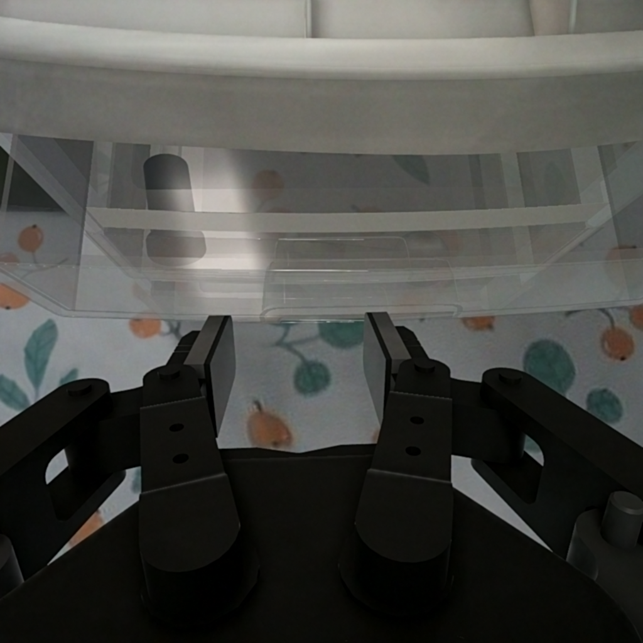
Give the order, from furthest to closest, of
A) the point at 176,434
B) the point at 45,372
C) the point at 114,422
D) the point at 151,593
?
the point at 45,372 → the point at 114,422 → the point at 176,434 → the point at 151,593

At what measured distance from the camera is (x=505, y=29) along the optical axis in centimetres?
12.8

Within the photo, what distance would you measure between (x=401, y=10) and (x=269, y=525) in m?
0.13

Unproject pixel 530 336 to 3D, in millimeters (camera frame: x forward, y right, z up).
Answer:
(312, 135, -10)

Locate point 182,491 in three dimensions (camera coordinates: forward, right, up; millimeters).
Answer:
(66, -19, -23)

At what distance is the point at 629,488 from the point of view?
7.6 centimetres

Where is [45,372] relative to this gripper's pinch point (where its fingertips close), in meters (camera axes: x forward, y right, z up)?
(0.140, -0.161, -0.023)

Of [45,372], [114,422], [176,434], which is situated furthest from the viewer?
[45,372]

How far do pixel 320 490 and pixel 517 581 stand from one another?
3.1cm

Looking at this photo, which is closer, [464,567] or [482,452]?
[464,567]

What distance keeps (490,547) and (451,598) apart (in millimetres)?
11

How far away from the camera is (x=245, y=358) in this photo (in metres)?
0.30

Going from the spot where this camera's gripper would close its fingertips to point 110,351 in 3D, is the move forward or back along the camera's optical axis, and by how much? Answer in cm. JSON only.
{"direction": "forward", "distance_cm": 14.5}

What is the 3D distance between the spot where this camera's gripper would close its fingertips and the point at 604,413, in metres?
0.24

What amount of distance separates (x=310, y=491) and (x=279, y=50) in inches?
3.39

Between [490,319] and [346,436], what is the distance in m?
0.12

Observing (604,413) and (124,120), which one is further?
(604,413)

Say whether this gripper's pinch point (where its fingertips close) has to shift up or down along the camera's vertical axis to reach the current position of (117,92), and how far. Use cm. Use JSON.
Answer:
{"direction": "up", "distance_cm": 5.9}

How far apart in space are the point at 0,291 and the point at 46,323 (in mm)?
38

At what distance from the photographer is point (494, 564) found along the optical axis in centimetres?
6.5

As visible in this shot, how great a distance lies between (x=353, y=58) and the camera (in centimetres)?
9.9

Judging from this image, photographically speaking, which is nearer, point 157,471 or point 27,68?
point 157,471

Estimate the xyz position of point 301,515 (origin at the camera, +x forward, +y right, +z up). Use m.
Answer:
(0.073, -0.003, -0.029)

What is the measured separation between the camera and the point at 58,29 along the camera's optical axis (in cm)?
9.9

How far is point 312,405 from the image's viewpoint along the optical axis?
295mm

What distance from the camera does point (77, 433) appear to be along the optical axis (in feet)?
0.32

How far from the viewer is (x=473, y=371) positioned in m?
0.30
